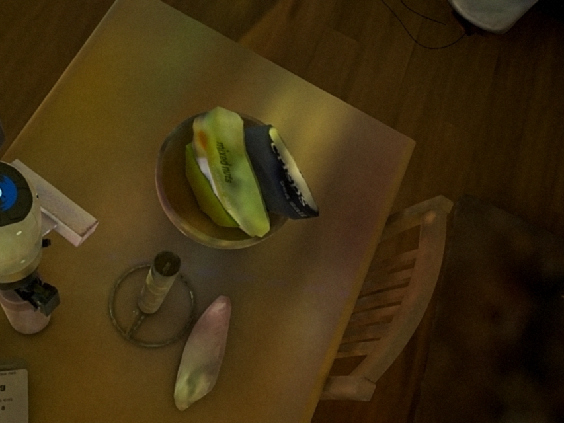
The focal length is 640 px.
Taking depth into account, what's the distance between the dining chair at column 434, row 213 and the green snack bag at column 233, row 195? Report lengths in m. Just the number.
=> 0.46
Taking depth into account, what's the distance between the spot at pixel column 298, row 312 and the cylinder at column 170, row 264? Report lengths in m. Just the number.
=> 0.37
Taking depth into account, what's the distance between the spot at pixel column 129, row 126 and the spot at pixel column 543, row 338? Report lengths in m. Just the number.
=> 1.69
